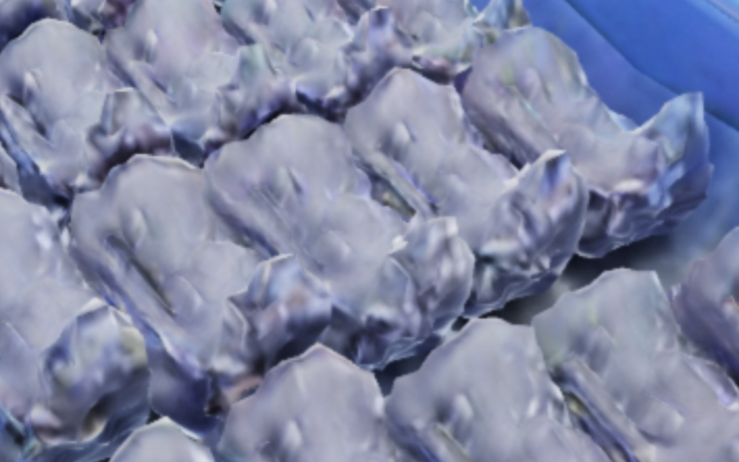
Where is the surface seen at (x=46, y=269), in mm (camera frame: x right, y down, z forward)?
(-72, 9, 236)

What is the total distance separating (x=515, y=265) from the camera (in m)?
0.25

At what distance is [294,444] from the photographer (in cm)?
21.3

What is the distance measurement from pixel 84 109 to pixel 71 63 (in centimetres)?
1.5

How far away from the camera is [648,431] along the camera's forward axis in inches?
9.19

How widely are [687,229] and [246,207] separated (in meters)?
0.12

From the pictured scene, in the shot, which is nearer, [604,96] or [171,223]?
[171,223]

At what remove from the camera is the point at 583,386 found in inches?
9.26

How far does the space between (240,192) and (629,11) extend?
115 mm

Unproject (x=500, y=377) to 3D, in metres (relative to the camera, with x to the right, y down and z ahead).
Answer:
(0.027, 0.030, 0.226)

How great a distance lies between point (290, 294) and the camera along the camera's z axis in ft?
0.72

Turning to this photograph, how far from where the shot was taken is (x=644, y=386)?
23.7 centimetres

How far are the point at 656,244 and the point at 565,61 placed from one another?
0.178 feet

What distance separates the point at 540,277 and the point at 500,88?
52 millimetres

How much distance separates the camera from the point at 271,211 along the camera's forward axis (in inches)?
9.82

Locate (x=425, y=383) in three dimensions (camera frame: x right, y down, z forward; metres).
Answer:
(0.011, 0.031, 0.224)

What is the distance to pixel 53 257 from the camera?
0.779 feet

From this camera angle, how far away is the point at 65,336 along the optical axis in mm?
205

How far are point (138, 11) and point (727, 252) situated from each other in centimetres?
16.3
